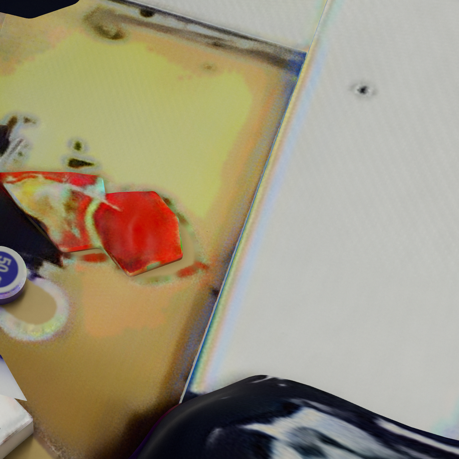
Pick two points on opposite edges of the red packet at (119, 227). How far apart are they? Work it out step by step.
Real span ≈ 20.5 cm
Edges: (10, 197), (182, 245)
Apparent span = √((182 − 10)² + (245 − 197)²) = 179 px
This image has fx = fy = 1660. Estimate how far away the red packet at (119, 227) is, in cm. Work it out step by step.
Depth = focal length × real span ÷ apparent span = 1660 × 20.5 ÷ 179 = 190.1 cm
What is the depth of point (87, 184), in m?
1.93
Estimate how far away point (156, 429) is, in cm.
179.9
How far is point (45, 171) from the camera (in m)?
1.94
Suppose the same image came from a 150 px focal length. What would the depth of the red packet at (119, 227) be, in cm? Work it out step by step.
Depth = focal length × real span ÷ apparent span = 150 × 20.5 ÷ 179 = 17.2 cm
